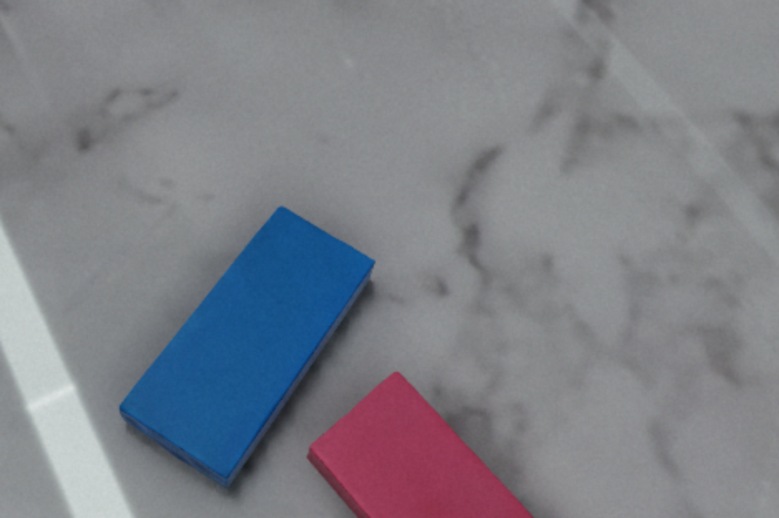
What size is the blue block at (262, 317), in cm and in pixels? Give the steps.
Real size ~ 4.3 cm
Opposite edges: (169, 453), (322, 230)
Apparent size = sqrt((322 - 169)**2 + (453 - 230)**2) = 270 px
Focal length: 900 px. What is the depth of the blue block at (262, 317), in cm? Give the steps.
Distance from the camera = focal length * real size / apparent size = 900 * 4.3 / 270 = 14.3 cm
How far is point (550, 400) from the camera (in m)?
0.153
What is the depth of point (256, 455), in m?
0.140
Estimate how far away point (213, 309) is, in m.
0.145
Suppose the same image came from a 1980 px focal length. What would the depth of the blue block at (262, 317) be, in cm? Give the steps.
Distance from the camera = focal length * real size / apparent size = 1980 * 4.3 / 270 = 31.5 cm
